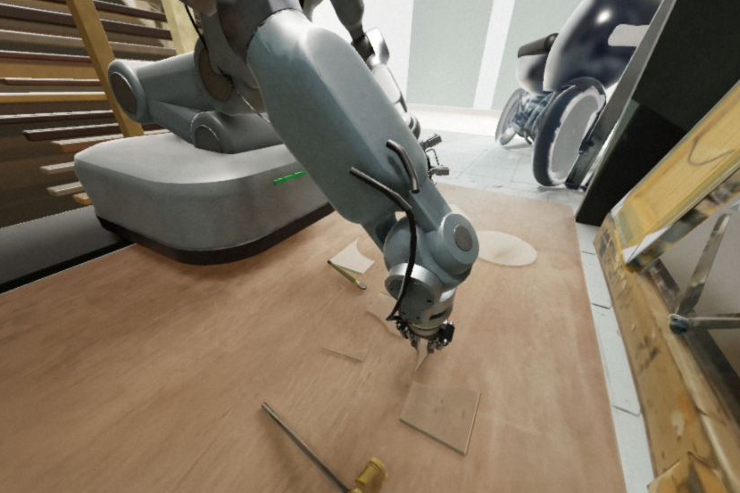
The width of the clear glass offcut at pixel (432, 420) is 4 in.
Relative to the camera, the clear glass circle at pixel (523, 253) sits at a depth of 35 in.
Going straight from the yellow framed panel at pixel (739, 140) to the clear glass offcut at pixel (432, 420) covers 32 in.
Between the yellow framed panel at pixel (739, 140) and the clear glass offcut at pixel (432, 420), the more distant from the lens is the yellow framed panel.
